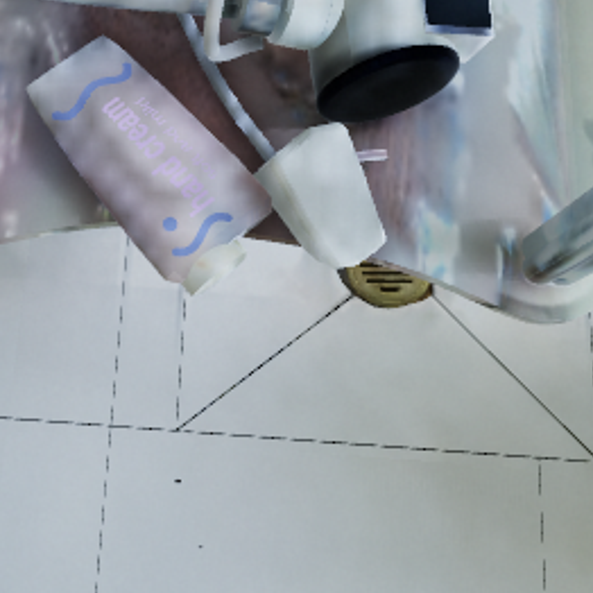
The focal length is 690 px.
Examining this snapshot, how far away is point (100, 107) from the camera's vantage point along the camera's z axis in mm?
326

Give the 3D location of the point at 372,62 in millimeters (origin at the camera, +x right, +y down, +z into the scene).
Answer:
(27, -100, 315)

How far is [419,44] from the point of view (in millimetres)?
316

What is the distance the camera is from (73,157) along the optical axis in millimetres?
321

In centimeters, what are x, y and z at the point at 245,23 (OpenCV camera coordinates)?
(-2.7, -12.0, 31.4)

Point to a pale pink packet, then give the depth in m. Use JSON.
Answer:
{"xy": [173, 168], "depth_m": 0.322}

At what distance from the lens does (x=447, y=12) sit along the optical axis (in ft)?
1.056

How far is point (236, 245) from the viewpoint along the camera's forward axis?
0.329 m

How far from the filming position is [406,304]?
810 millimetres

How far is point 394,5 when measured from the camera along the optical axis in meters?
0.315

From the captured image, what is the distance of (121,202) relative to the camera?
1.043 feet
